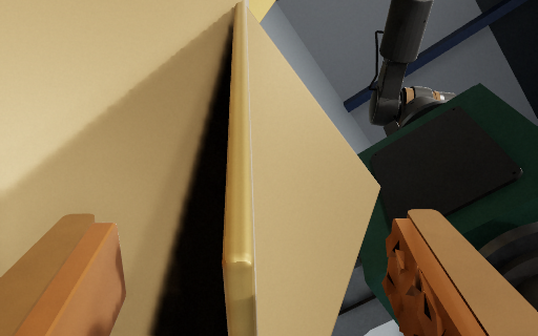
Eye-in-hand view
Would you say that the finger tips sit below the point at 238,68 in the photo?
Yes.
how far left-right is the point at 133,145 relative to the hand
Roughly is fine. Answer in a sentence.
To be in line with the point at 133,145, the fingertips should slide 3 cm left.
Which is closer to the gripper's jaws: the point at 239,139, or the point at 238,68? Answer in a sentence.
The hand is nearer to either the point at 239,139 or the point at 238,68, and that one is the point at 239,139.
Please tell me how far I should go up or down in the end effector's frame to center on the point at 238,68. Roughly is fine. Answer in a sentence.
In the gripper's frame, the vertical correction needed to align with the point at 238,68 is 2 cm up.
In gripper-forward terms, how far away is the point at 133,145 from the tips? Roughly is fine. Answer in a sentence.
In the pointing direction, the distance still to close between the jaws and the point at 133,145 is 6 cm.
